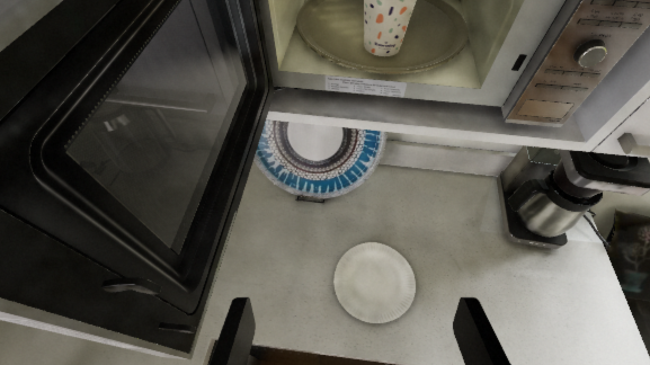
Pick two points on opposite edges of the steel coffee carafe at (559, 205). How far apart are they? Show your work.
Actual span ≈ 16.9 cm
Edge pixels: (534, 179), (576, 223)
Span in the image = √((576 - 534)² + (223 - 179)²) = 61 px
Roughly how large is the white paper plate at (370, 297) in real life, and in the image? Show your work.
Actual span ≈ 22.5 cm
Edge pixels: (344, 254), (403, 313)
Span in the image = √((403 - 344)² + (313 - 254)²) = 83 px
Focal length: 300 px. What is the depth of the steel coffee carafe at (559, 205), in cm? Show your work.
Depth = focal length · actual span / span in the image = 300 · 16.9 / 61 = 83.1 cm
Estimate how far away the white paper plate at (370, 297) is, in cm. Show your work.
Depth = focal length · actual span / span in the image = 300 · 22.5 / 83 = 81.3 cm
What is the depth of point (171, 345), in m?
0.246
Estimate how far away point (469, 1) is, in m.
0.568
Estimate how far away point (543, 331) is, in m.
0.796
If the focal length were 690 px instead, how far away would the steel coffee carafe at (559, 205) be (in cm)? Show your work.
Depth = focal length · actual span / span in the image = 690 · 16.9 / 61 = 191.2 cm
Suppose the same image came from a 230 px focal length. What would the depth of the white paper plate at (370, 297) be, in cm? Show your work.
Depth = focal length · actual span / span in the image = 230 · 22.5 / 83 = 62.3 cm
